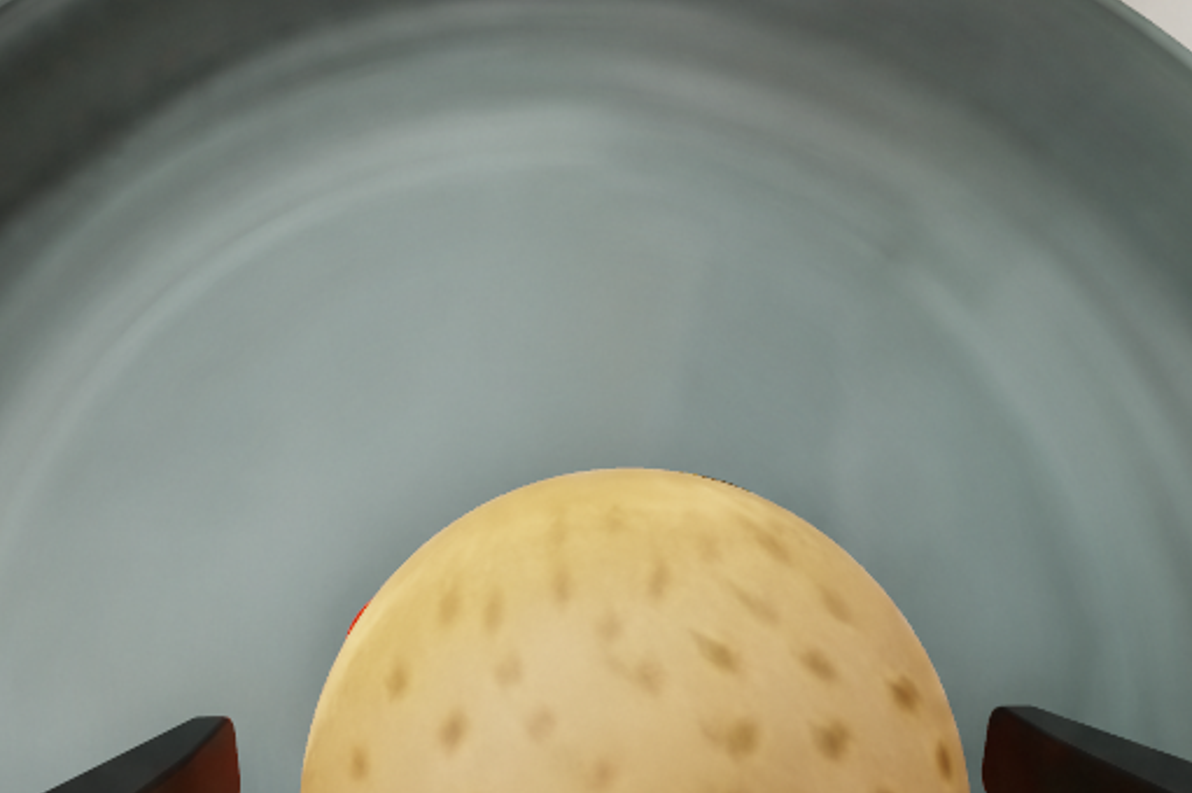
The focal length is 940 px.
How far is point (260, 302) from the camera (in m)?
0.158
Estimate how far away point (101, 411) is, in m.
0.154
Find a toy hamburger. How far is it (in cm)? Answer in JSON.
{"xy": [568, 700], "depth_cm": 8.1}
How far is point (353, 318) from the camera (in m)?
0.158
